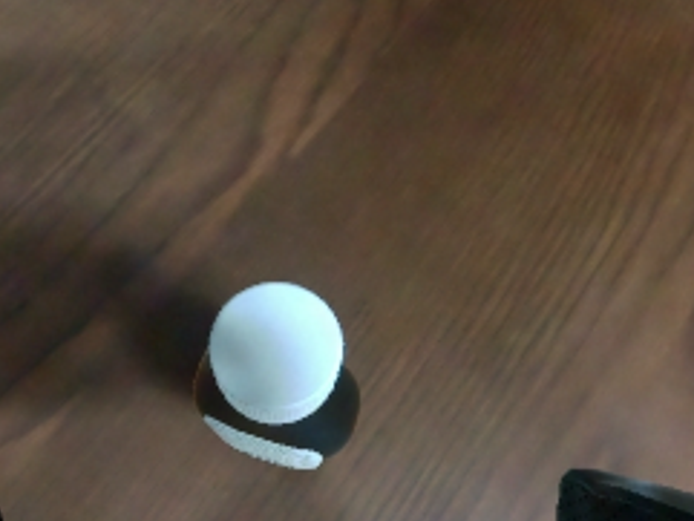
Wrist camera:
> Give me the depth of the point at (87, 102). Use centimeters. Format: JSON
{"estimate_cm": 28.3}
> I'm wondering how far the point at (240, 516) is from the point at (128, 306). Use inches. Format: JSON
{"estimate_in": 3.8}
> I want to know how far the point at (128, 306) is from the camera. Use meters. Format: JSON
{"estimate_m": 0.245}
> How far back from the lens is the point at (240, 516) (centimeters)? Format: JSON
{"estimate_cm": 21.8}
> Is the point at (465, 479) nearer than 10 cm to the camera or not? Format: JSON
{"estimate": false}
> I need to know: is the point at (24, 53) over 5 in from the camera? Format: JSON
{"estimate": true}
